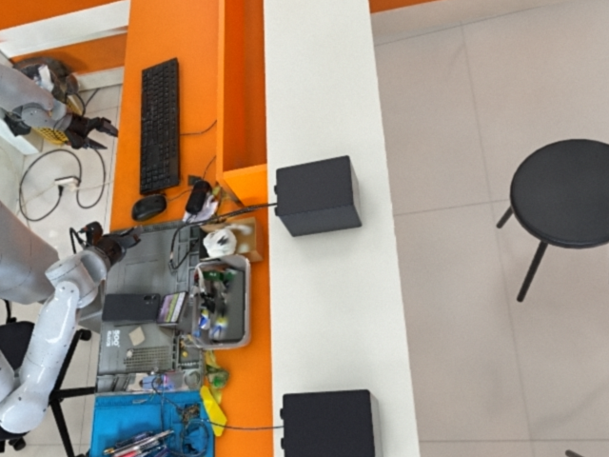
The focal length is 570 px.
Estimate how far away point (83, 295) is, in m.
1.209
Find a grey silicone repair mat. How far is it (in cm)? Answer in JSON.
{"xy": [110, 366], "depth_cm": 145.2}
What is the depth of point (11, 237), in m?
1.321
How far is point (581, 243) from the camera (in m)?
1.421
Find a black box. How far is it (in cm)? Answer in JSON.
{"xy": [334, 184], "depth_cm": 109.4}
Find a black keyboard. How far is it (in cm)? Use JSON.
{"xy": [158, 159], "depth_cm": 161.5}
